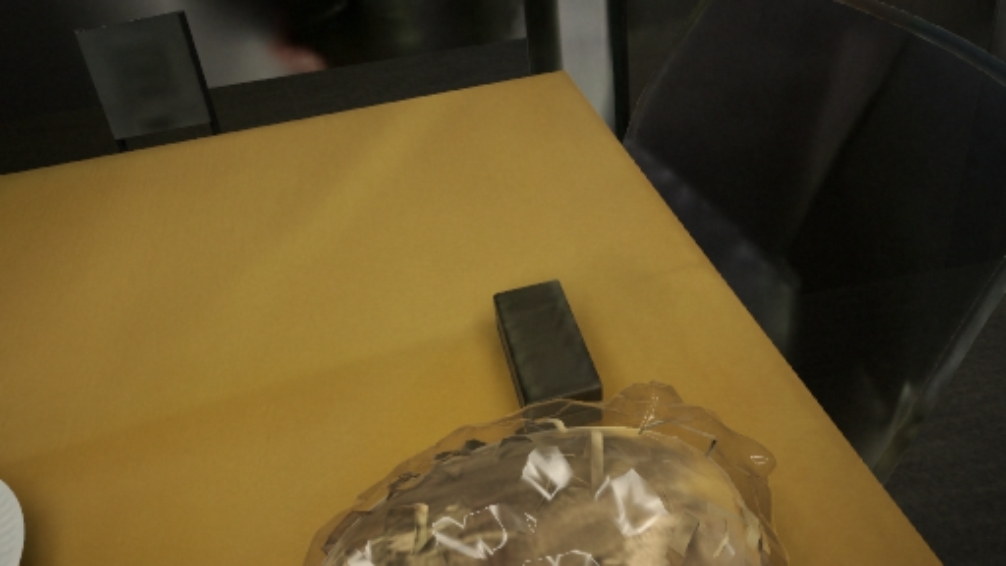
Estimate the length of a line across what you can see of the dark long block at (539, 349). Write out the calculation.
True size ≈ 5.4 cm
Edge pixels: (507, 359), (583, 337)
Apparent size = √((583 − 507)² + (359 − 337)²) = 79 px
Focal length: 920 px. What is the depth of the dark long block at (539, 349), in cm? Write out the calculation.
Distance from the camera = focal length × true size ÷ apparent size = 920 × 5.4 ÷ 79 = 62.9 cm
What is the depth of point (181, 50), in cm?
120.0
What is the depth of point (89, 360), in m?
0.71
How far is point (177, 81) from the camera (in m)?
1.22
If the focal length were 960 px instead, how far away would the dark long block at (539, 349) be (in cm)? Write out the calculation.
Distance from the camera = focal length × true size ÷ apparent size = 960 × 5.4 ÷ 79 = 65.6 cm
